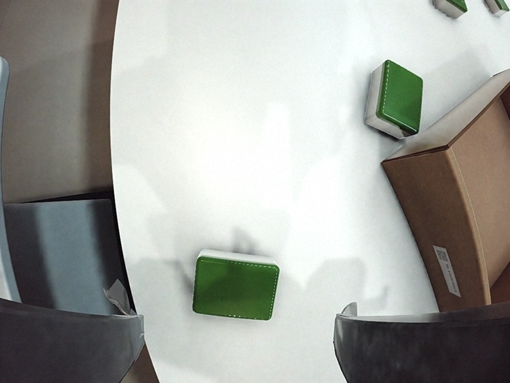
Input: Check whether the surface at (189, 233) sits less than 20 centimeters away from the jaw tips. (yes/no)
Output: Yes.
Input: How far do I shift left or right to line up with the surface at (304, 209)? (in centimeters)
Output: Looks like 3.6 centimeters right.
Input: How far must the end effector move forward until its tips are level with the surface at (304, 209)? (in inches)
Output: Looks like 2.8 inches.
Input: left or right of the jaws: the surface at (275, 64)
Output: From what I can see, right.
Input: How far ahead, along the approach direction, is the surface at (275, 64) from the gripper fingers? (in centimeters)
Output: It's 6.2 centimeters.
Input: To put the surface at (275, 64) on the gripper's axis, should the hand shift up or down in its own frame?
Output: Shift up.
